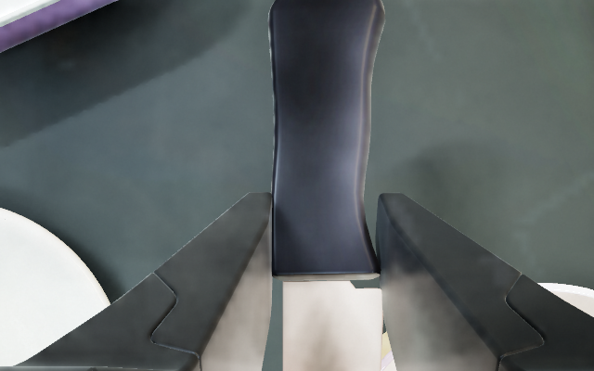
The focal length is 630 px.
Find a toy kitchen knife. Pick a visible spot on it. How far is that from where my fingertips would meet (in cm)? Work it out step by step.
Where the fingertips would meet: at (315, 221), depth ≈ 10.9 cm
Toy kitchen knife: at (312, 113), depth ≈ 10.6 cm
Forward = object depth − fingertip depth = 10.6 − 10.9 = -0.3 cm
Right of the fingertips ≈ -0.1 cm
Down from the fingertips ≈ -1.8 cm
Straight-line distance = √(forward² + right² + down²) = √((-0.3)² + (-0.1)² + (-1.8)²) = 1.8 cm
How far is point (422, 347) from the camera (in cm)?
8.0
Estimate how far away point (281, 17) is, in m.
0.11
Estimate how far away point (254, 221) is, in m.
0.09
